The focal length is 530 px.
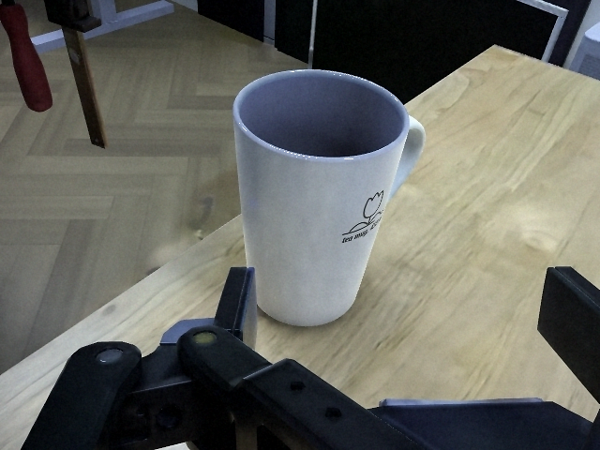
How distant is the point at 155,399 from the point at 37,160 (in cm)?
159.9

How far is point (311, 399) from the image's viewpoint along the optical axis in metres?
0.09

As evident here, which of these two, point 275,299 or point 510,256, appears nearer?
point 275,299

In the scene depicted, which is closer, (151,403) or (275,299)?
(151,403)

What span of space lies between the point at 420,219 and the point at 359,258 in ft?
0.42

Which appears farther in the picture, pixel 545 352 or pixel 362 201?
pixel 545 352

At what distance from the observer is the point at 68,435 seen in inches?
3.31

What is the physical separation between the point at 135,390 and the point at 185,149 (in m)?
1.56

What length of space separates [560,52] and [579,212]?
1.28 m

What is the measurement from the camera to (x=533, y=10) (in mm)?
1238

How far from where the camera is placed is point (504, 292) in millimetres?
347

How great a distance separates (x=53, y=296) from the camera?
1.16 m

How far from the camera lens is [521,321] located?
0.33 metres

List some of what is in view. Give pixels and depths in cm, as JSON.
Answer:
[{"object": "white mug", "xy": [335, 148], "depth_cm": 30.9}]

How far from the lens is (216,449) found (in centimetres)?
11.2

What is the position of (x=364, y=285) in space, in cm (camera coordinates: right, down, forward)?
(4.2, 3.9, 34.3)

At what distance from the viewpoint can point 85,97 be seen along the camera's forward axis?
0.48 metres

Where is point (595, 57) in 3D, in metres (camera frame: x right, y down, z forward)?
(0.648, -0.367, 1.161)
